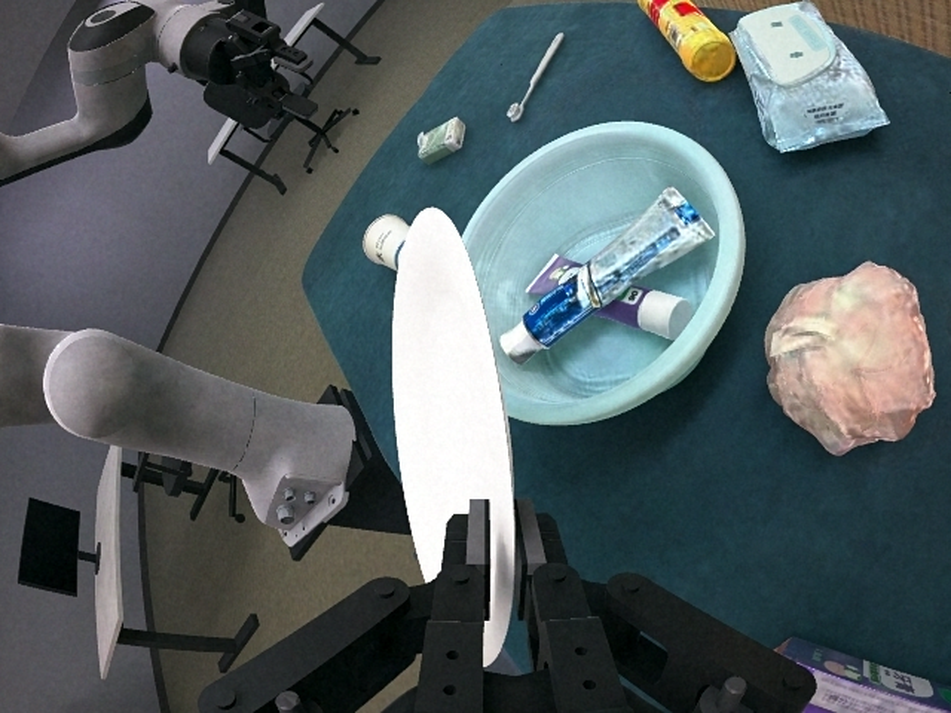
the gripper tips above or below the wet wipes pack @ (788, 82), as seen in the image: Below
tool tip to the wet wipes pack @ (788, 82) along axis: 207 millimeters
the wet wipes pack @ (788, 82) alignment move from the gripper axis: Right: 244 millimeters / up: 234 millimeters
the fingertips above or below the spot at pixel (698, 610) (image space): Above
